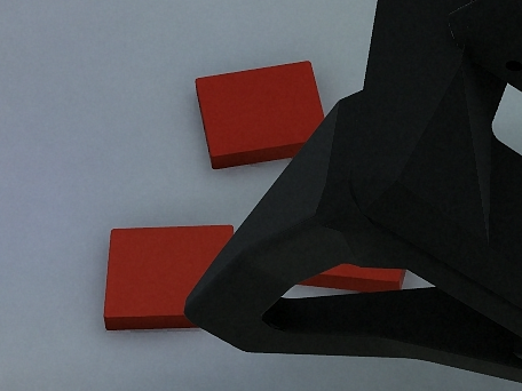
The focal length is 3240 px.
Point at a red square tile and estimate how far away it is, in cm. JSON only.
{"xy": [274, 120], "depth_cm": 69.8}
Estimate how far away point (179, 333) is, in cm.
66.0
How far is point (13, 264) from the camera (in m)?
0.679
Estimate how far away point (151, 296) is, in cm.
66.2
